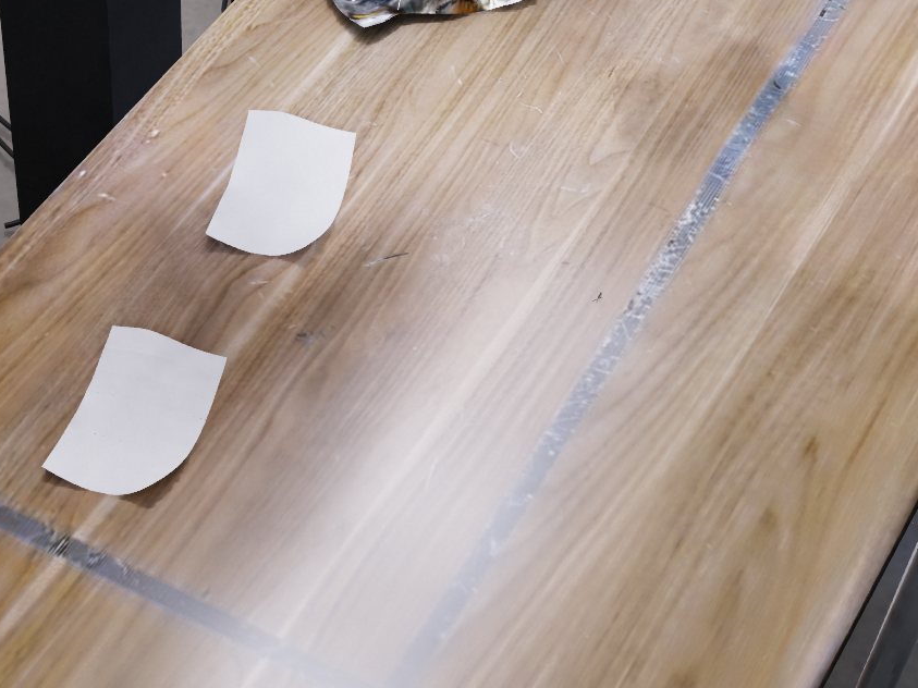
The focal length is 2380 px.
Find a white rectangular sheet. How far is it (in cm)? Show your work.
Location: (261, 200)
Edge pixels: (233, 168), (339, 206)
Apparent size = √((339 − 233)² + (206 − 168)²) = 113 px
Actual size ≈ 9.8 cm
Distance = focal length × actual size / apparent size = 2380 × 9.8 / 113 = 206.4 cm
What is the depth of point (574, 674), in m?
1.675
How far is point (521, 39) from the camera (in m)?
2.133
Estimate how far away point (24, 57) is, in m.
2.574
